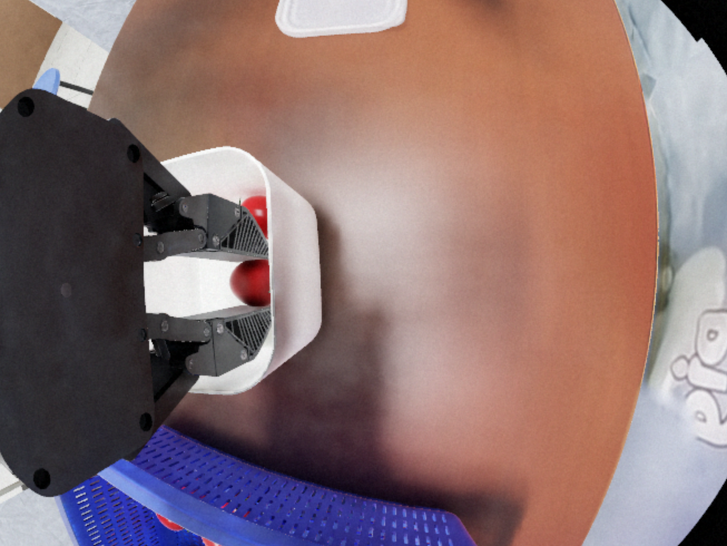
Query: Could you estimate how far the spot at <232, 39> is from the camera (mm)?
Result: 240
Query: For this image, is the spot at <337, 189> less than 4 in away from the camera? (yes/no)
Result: no
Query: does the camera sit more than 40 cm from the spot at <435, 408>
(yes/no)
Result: no
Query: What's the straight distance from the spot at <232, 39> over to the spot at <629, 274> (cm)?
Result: 39.8
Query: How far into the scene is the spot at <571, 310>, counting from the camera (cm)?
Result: 20.0
